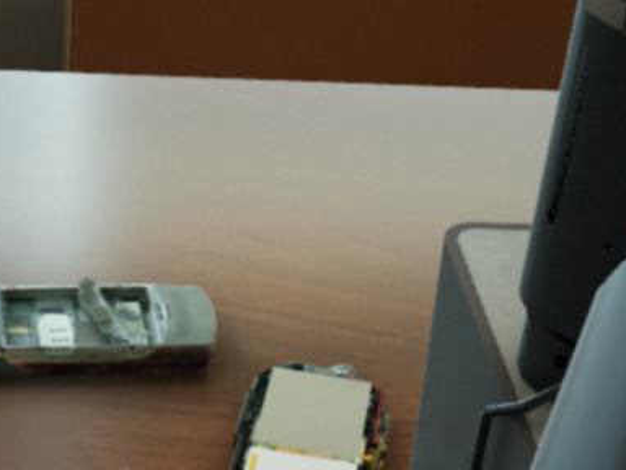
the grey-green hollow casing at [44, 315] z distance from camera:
0.693 meters.
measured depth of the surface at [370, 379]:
0.699 meters.
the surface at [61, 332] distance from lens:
0.684 meters.
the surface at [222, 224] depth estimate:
0.797 meters.
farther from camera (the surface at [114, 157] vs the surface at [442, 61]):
The surface at [442, 61].
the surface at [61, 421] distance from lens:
0.652 meters.
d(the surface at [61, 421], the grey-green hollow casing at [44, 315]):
0.059 meters.
